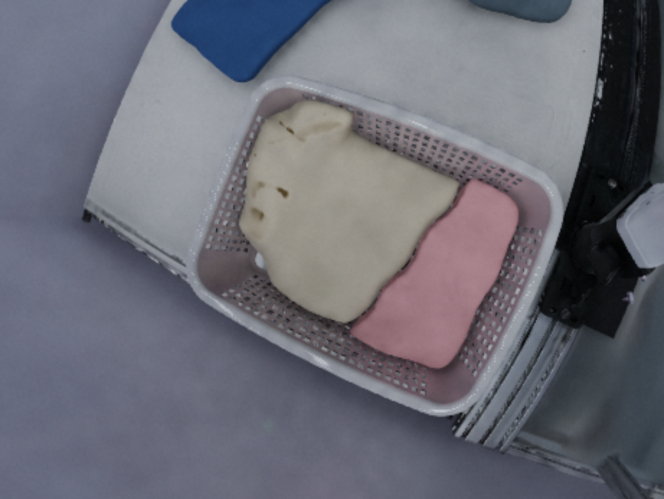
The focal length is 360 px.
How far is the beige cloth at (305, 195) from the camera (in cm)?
40.4
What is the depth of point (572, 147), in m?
0.361
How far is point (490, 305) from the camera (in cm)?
34.1
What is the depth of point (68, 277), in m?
0.411
